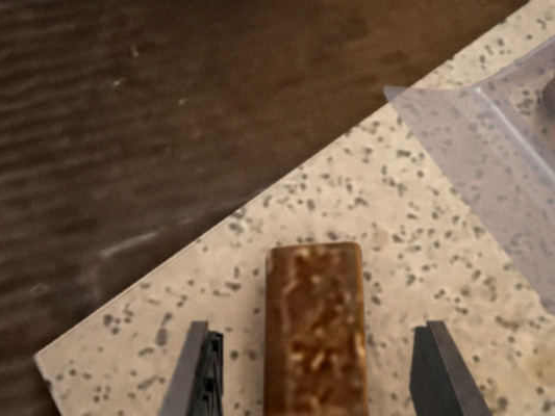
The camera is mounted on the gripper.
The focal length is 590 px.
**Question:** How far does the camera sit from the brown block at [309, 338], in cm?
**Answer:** roughly 16.8 centimeters

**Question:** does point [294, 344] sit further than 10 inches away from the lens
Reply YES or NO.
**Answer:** NO

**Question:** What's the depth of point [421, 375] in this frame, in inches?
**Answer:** roughly 5.2 inches

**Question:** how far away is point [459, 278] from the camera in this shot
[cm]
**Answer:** roughly 20.1 centimeters

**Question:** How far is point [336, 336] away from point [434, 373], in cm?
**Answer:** roughly 4.8 centimeters

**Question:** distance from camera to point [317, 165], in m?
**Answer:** roughly 0.216 meters

